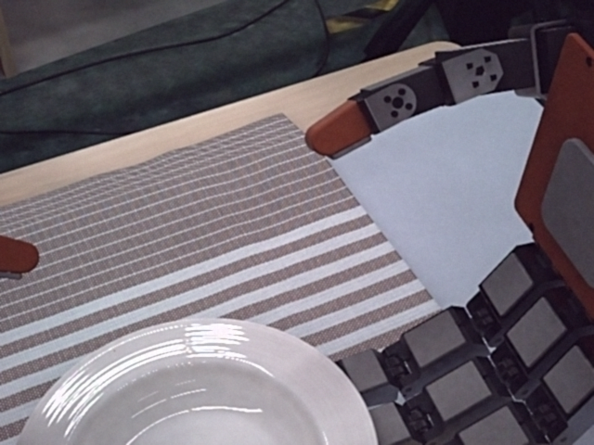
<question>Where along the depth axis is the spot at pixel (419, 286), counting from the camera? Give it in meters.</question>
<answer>0.77 meters</answer>
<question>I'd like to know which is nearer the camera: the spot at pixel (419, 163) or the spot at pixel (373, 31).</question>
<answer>the spot at pixel (419, 163)</answer>
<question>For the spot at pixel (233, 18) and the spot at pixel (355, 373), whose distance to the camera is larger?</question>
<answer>the spot at pixel (233, 18)</answer>
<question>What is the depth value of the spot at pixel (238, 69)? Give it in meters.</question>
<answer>2.02 meters</answer>
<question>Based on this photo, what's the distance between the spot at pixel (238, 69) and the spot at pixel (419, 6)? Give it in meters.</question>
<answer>0.39 meters</answer>
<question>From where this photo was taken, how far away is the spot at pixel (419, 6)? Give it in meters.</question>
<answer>1.88 meters</answer>
